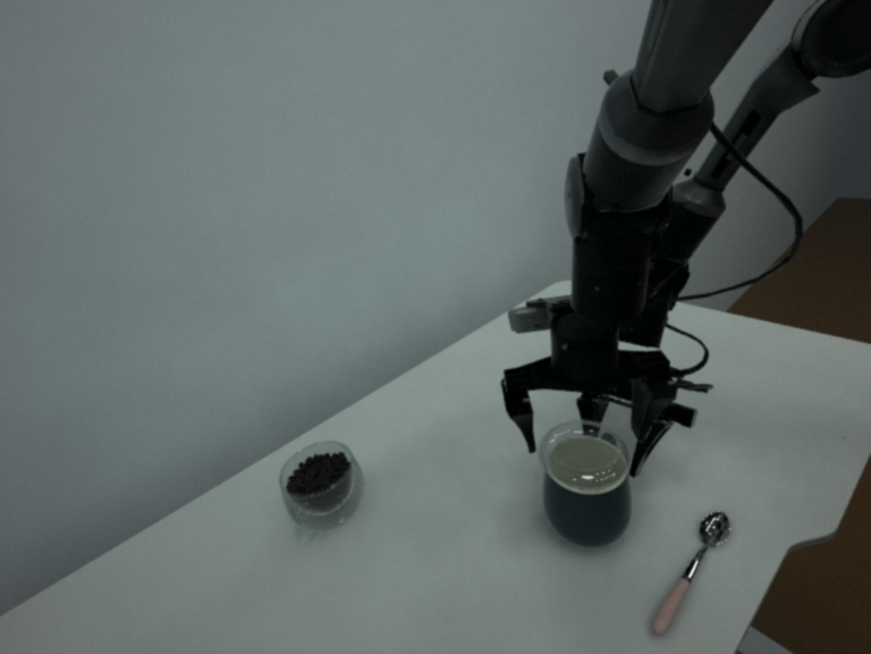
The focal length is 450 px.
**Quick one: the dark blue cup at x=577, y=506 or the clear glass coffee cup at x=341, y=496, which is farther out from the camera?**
The clear glass coffee cup

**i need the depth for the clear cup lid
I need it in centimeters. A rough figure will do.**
46 centimetres

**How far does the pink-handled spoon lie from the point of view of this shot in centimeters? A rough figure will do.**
48 centimetres

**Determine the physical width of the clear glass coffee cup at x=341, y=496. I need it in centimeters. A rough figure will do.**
10 centimetres

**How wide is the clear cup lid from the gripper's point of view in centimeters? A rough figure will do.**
9 centimetres

